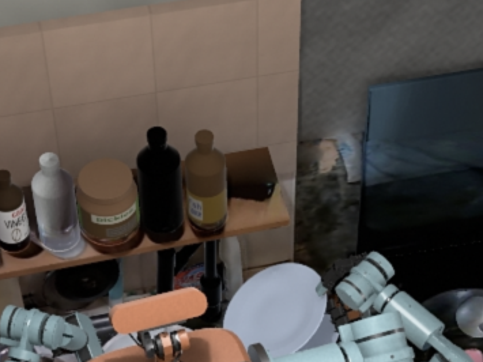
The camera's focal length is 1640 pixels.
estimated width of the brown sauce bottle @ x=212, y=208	0.07 metres
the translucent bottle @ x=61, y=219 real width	0.08 metres
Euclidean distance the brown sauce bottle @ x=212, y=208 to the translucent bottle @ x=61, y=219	0.29 metres
